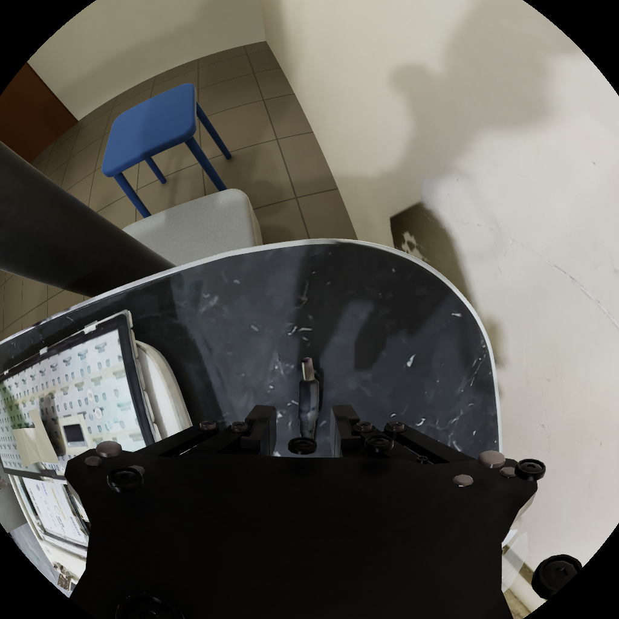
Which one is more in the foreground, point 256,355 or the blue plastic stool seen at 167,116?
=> Point 256,355.
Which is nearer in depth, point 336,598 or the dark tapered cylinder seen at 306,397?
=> Point 336,598.
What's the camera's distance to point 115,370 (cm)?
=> 10.7 centimeters.
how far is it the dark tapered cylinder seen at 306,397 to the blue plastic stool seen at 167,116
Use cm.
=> 81.0 centimeters.
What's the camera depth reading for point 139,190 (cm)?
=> 97.8 centimeters.
